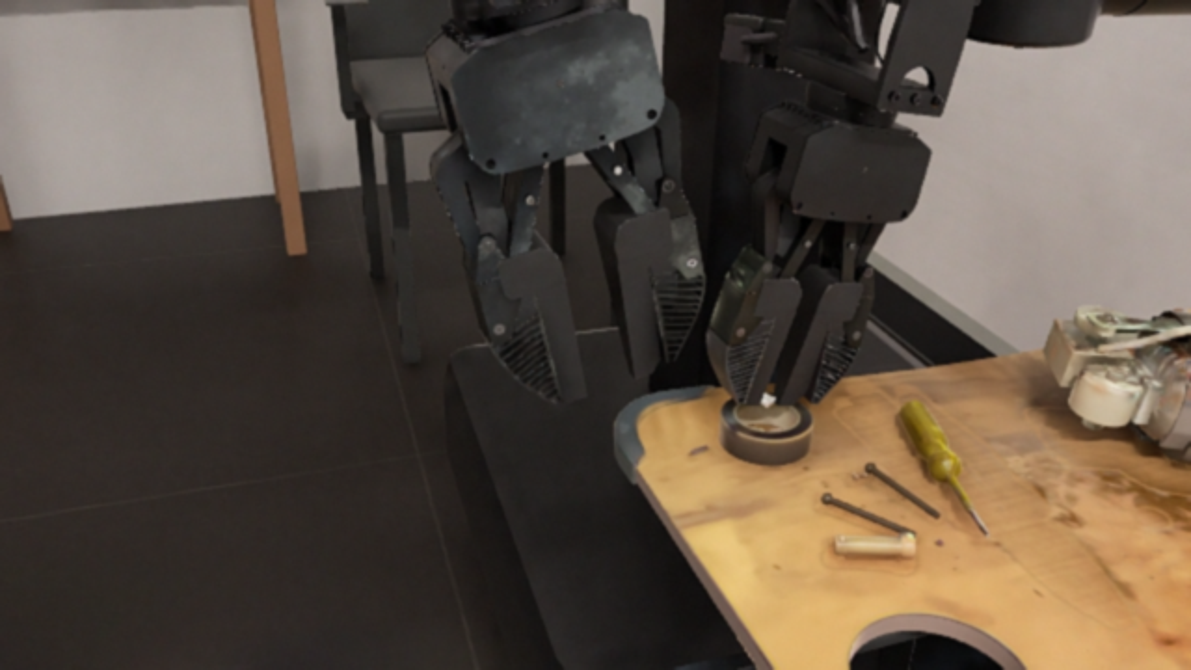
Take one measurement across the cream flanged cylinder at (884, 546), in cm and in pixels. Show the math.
True span ≈ 4.1 cm
Edges: (832, 546), (915, 546)
Span in the image = 915 - 832 = 83 px
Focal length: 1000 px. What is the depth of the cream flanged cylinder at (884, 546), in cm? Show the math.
Distance from the camera = focal length * true span / span in the image = 1000 * 4.1 / 83 = 49.4 cm
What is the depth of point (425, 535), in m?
1.331
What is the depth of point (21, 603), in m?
1.206
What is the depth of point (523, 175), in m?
0.401
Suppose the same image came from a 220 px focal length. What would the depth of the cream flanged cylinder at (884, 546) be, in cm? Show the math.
Distance from the camera = focal length * true span / span in the image = 220 * 4.1 / 83 = 10.9 cm
